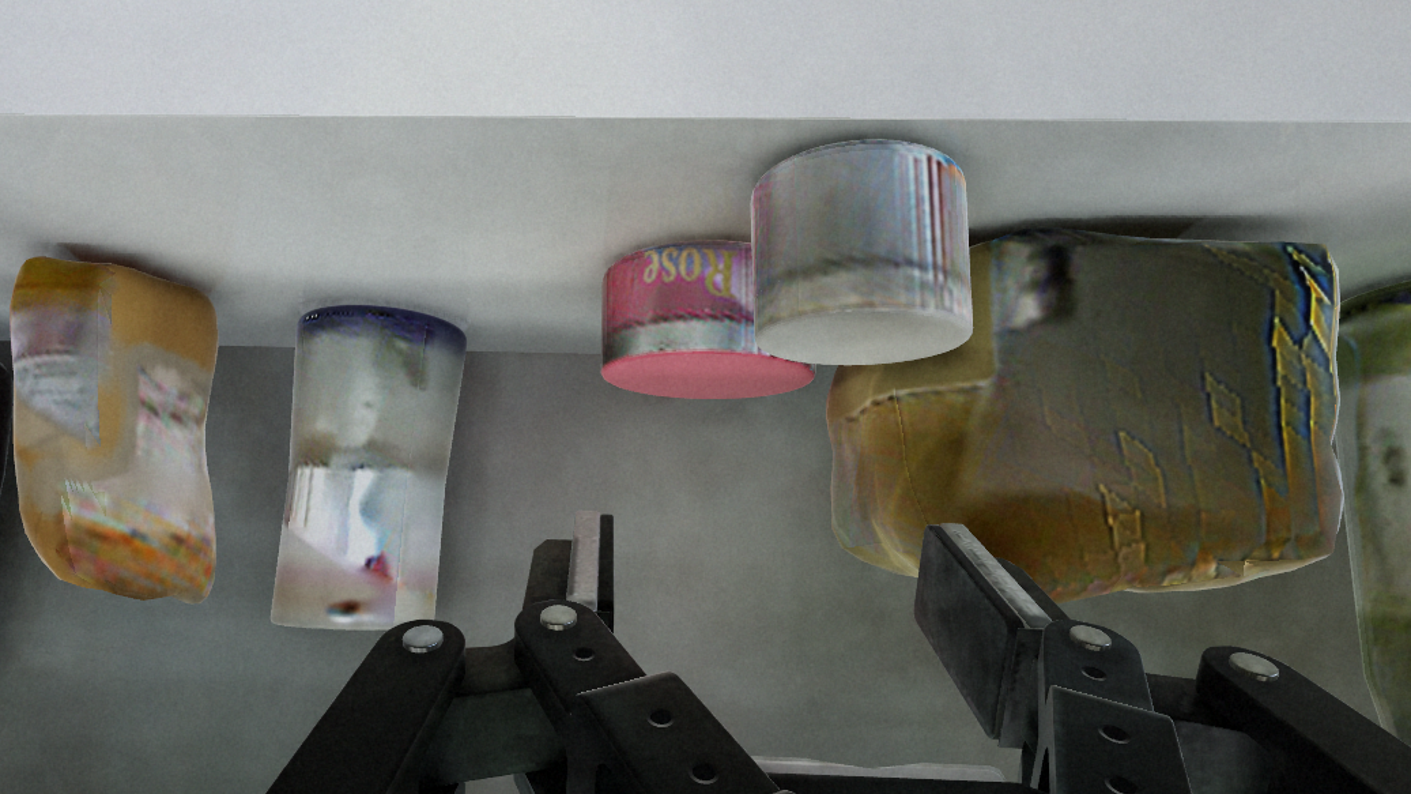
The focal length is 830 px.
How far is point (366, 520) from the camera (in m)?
0.290
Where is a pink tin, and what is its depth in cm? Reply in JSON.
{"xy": [629, 283], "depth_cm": 23.9}
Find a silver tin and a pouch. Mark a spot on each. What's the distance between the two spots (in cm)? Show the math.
Silver tin: at (845, 192), depth ≈ 17.2 cm
Pouch: at (136, 390), depth ≈ 24.7 cm
Gap in the image plane ≈ 19.5 cm
Depth gap = 24.7 − 17.2 = 7.5 cm
Straight-line distance = √(gap in the image plane² + depth gap²) = √(19.5² + 7.5²) = 20.9 cm
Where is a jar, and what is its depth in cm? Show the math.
Pixel: (372, 574)
Edges: (355, 630), (384, 306)
Apparent size = √((384 − 355)² + (630 − 306)²) = 325 px
True size ≈ 11.3 cm
Distance from the camera = focal length × true size / apparent size = 830 × 11.3 / 325 = 28.9 cm
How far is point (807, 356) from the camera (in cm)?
20.1
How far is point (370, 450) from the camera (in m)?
0.295
